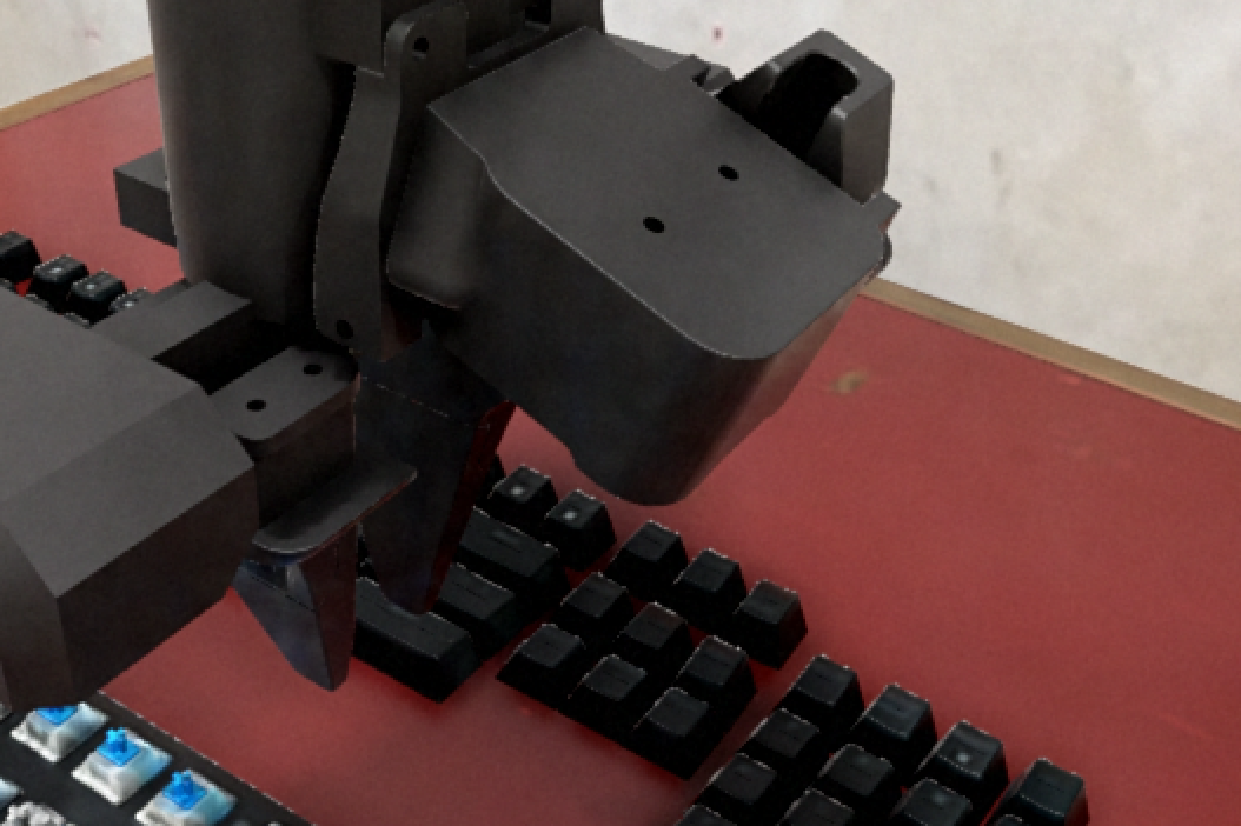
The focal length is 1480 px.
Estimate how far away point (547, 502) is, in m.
0.41
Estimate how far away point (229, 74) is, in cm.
20.3
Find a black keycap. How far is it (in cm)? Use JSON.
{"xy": [615, 714], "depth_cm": 34.9}
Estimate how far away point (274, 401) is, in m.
0.21
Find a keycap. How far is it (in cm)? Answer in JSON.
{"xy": [766, 624], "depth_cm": 37.1}
